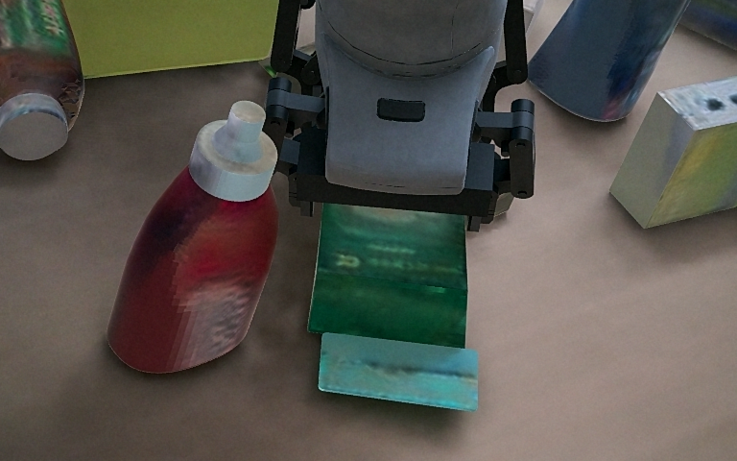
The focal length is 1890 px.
Operator: is the camera less than 2.4 m away from the green package at pixel <378, 303>
Robot: yes
Operator: i need the depth for pixel <701, 110>
(in metres)
Robot: 1.151
Operator: At what distance from the camera does pixel <198, 337> appear (metres)?
Robot: 0.966
Operator: what depth is the red ketchup bottle at pixel <188, 298> at
(in metres)
Robot: 0.940
Operator: I want the one farther from the camera, pixel <364, 147> or pixel <618, 16>.
Robot: pixel <618, 16>
Operator: What is the depth value of pixel <237, 75> (metres)?
Robot: 1.184
Operator: Pixel <569, 11> vs pixel <267, 220>: is the first one nearer the camera?
Robot: no
